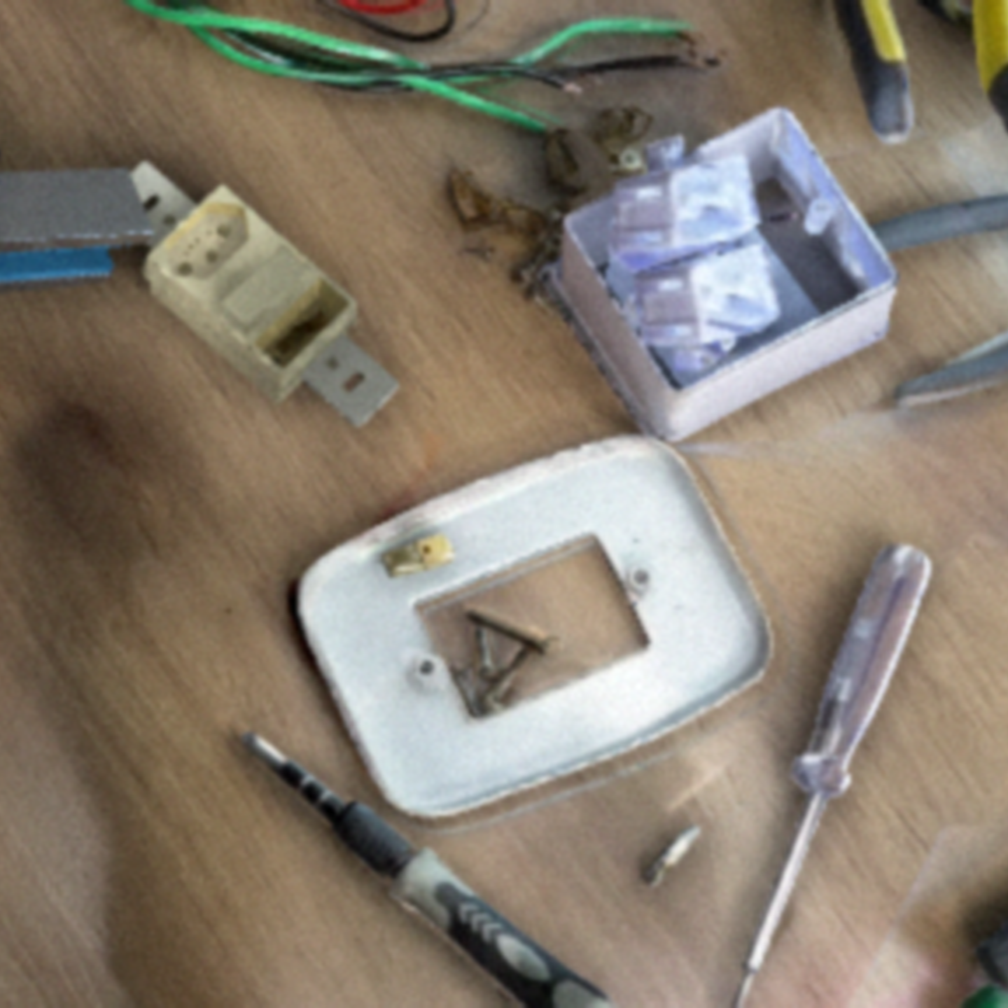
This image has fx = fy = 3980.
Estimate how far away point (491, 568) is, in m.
1.19
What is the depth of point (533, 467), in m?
1.20
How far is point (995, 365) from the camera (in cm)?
122.3
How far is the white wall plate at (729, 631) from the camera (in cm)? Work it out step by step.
Actual size ~ 12.9 cm
Edge pixels: (339, 709), (727, 537)
Size in the image = sqrt((727 - 339)**2 + (709 - 537)**2) = 424 px
Depth = focal length * actual size / size in the image = 3980 * 12.9 / 424 = 121.1 cm
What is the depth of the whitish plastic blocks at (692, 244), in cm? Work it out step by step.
Actual size ~ 4.1 cm
Edge pixels: (616, 261), (745, 233)
Size in the image = sqrt((745 - 616)**2 + (261 - 233)**2) = 132 px
Depth = focal length * actual size / size in the image = 3980 * 4.1 / 132 = 123.6 cm
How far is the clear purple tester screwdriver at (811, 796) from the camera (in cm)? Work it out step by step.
Actual size ~ 13.8 cm
Edge pixels: (742, 968), (912, 546)
Size in the image = sqrt((912 - 742)**2 + (968 - 546)**2) = 455 px
Depth = focal length * actual size / size in the image = 3980 * 13.8 / 455 = 120.7 cm
